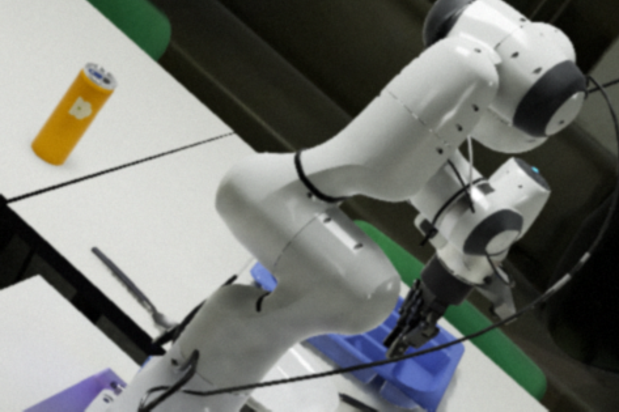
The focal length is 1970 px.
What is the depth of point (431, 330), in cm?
278.9
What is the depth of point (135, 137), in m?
3.175
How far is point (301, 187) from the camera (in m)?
2.254
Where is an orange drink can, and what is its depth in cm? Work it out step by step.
Position in the image: (49, 140)
Edge pixels: (42, 160), (104, 69)
Apparent span = sqrt((104 - 42)**2 + (160 - 69)**2) = 110 px
Physical span ~ 16.3 cm
Distance = focal length * physical span / apparent span = 1970 * 16.3 / 110 = 291.9 cm
